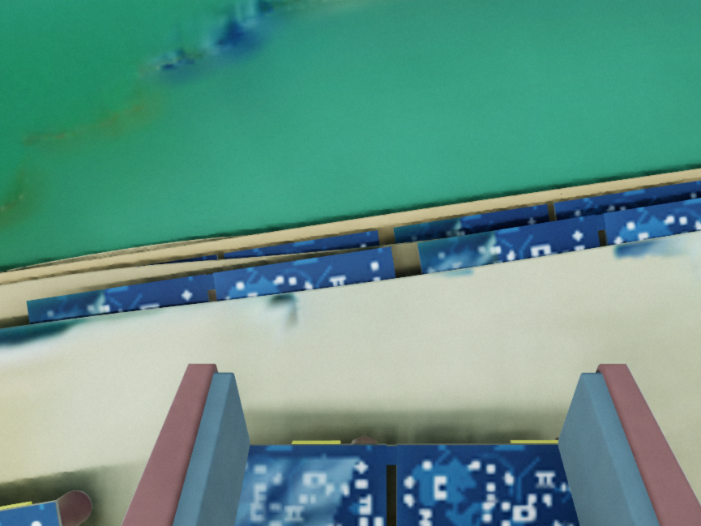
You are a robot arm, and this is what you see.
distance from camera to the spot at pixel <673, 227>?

Somewhere near 15.0 cm.

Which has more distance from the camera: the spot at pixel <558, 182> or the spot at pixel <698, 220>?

Looks like the spot at pixel <558, 182>.

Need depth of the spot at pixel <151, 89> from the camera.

Roughly 25.4 cm.

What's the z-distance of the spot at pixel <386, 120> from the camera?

It's 24.9 cm away.

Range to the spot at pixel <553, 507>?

Maybe 12.3 cm.

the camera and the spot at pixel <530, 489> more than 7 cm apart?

Yes.

